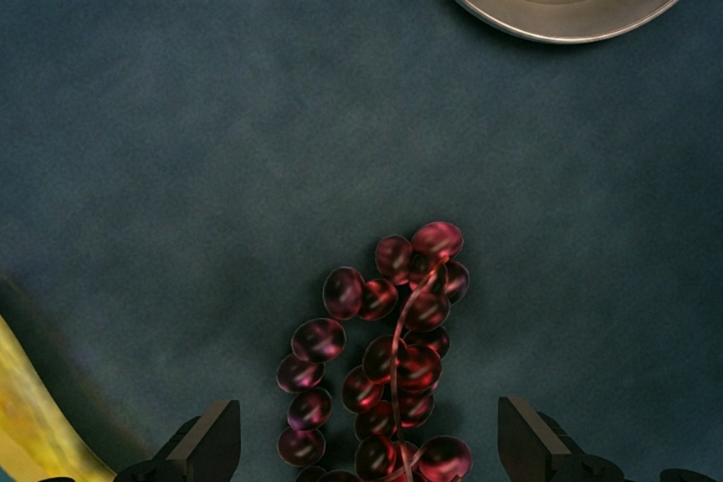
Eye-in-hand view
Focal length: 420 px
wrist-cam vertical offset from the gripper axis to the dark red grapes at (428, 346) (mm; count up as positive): +18
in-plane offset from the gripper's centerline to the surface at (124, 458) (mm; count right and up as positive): [-108, -37]
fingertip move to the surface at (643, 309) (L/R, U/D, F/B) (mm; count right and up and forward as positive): [+121, +29, +42]
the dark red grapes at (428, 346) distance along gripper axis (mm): 23
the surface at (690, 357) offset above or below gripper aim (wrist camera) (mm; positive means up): +7
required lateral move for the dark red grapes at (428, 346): right
